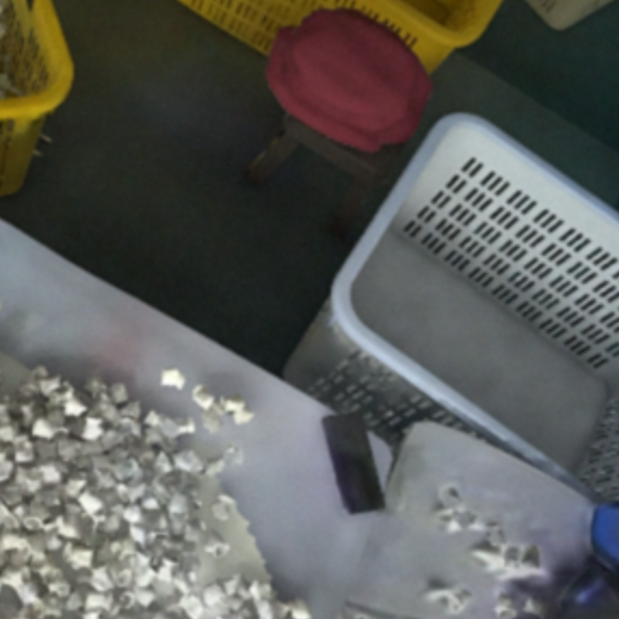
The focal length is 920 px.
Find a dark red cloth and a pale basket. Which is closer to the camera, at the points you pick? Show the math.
Dark red cloth: at (386, 81), depth: about 181.9 cm
Pale basket: at (390, 310), depth: about 202.3 cm
Depths: 181.9 < 202.3
Closer to the camera: dark red cloth
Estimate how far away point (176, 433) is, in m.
1.320
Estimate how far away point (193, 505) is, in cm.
128.4
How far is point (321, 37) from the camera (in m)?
1.829
